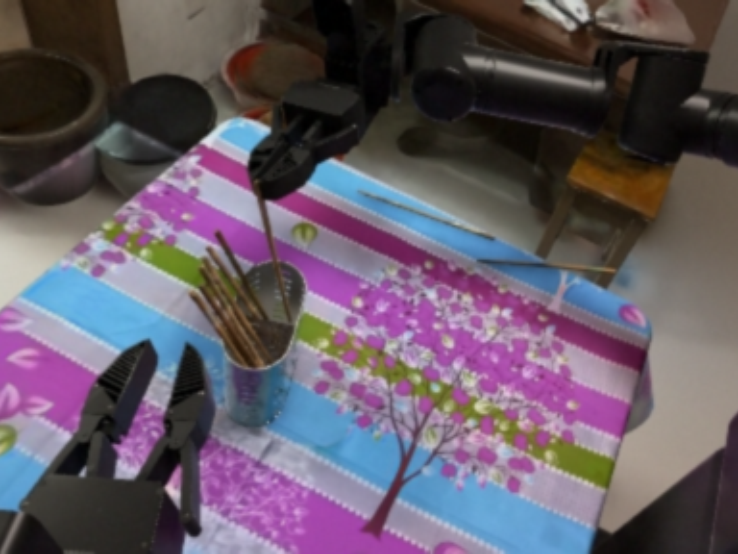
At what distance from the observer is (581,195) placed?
167.2 centimetres

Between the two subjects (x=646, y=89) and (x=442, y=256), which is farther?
(x=442, y=256)

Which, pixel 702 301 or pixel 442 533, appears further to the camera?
pixel 702 301

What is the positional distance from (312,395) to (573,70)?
0.508 metres

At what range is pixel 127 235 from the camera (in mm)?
993

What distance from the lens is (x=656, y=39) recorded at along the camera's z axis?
145.7cm

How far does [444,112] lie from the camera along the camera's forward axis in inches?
31.52

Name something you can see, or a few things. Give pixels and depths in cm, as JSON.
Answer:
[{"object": "plastic bag", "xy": [656, 20], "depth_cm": 147.6}]

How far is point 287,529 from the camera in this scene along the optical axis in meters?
0.770

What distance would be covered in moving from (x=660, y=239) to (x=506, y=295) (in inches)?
53.59

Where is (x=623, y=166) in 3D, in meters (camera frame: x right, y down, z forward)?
(0.637, -0.277, 1.683)

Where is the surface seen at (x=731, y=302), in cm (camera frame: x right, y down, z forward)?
(110.2, 7.9, 202.6)

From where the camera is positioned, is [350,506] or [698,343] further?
[698,343]

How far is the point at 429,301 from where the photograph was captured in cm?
99.7

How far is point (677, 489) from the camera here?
0.805 meters

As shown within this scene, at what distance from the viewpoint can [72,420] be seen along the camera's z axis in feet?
2.674

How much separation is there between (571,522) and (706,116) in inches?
19.63

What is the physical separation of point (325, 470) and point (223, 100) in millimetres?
1758
